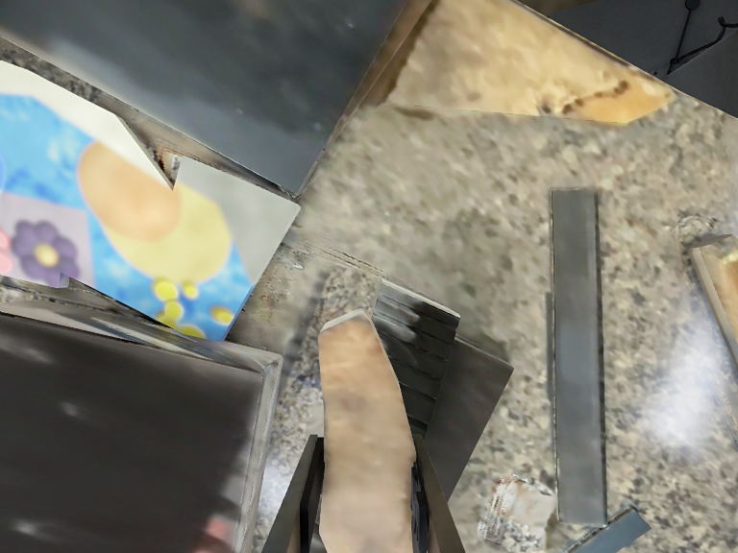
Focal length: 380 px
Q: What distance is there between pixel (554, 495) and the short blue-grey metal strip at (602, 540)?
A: 1.9 in
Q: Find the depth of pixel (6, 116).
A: 11.4 in
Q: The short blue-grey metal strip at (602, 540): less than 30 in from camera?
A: yes
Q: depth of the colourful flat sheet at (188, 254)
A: 11.4 in
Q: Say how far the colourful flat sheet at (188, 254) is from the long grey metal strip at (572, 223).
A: 11.7 in
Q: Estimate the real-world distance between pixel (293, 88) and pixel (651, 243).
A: 11.8 in
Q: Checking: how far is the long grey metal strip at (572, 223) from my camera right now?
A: 11.5 in
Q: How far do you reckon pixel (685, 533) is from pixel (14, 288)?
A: 22.4 in
